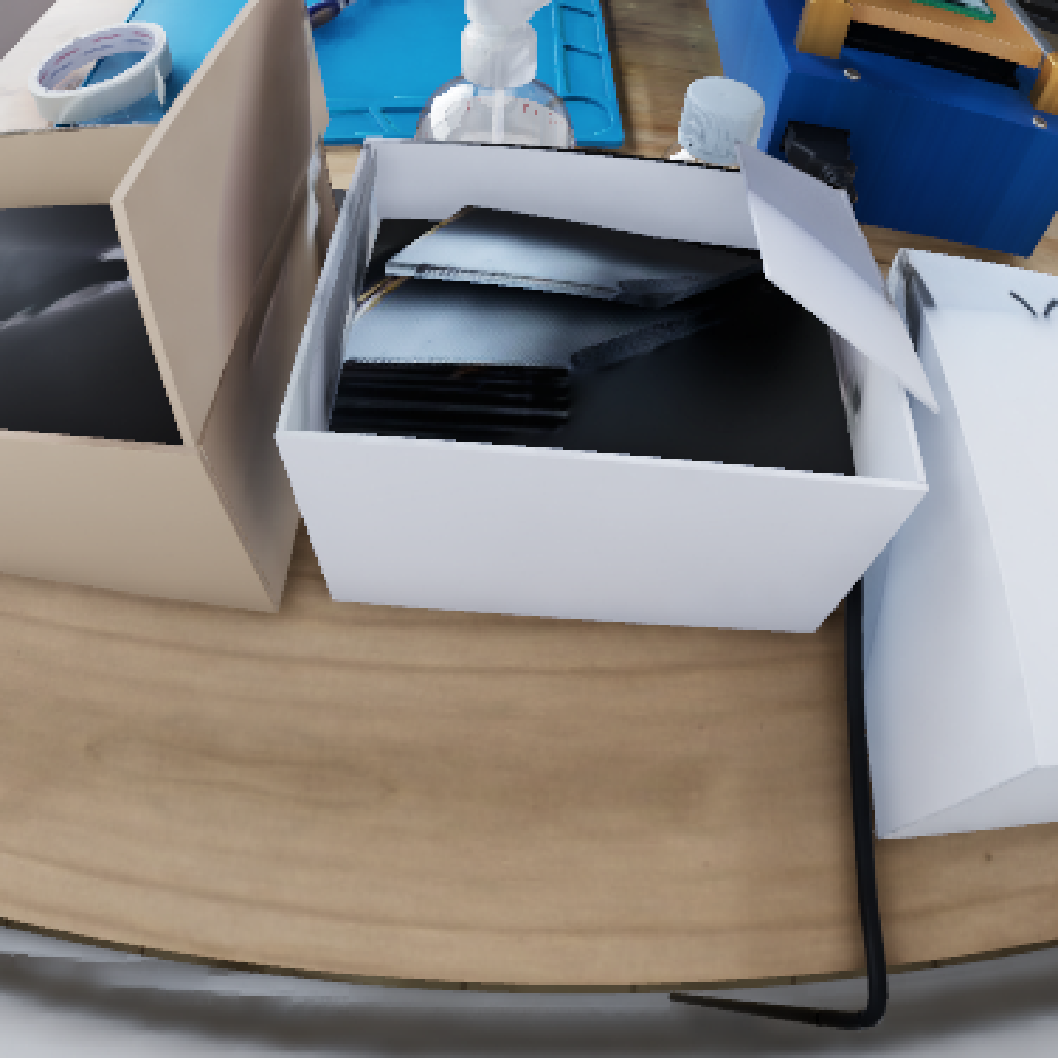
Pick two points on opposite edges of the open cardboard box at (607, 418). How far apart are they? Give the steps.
True span ≈ 16.1 cm
Opposite edges: (596, 618), (623, 154)
Span in the image = √((623 − 596)² + (618 − 154)²) = 465 px
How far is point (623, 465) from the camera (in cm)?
21.2
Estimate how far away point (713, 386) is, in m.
0.265
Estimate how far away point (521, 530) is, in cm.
24.4
